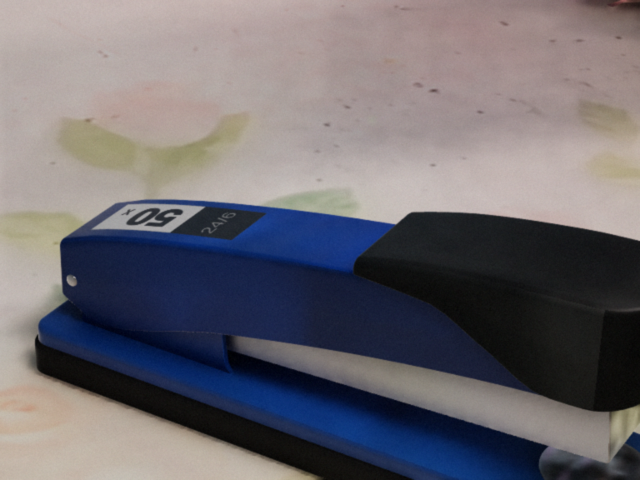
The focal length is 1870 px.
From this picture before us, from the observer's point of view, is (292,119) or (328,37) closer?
(292,119)

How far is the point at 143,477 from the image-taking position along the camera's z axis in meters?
0.413

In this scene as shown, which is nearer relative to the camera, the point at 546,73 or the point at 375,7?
the point at 546,73

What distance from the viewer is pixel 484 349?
383 mm

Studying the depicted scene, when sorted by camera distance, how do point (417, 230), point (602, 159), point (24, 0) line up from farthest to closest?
point (24, 0) → point (602, 159) → point (417, 230)

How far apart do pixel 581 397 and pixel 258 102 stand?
0.768 feet

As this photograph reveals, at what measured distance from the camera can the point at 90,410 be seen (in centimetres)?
43.5

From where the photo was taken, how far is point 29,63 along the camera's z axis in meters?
0.605

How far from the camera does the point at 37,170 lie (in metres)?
0.540

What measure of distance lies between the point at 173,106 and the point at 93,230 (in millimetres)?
149

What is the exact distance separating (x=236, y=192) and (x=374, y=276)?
5.78 inches

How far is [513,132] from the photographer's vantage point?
1.864 feet

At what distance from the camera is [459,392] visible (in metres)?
0.398

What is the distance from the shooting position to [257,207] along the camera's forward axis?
1.410 ft

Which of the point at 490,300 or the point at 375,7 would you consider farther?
the point at 375,7

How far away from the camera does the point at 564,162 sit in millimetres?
551

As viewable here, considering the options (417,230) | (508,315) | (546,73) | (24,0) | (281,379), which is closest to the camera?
(508,315)

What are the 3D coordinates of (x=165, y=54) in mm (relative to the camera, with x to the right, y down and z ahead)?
(-51, -61, 613)

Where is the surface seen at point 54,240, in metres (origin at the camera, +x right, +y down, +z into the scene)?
(-0.072, 0.000, 0.505)

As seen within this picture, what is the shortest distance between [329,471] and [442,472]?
0.092 feet

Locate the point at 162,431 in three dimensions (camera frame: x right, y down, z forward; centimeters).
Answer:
(-3.6, 4.4, 42.8)

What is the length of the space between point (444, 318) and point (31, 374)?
0.115 metres

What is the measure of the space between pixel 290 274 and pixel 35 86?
212 mm
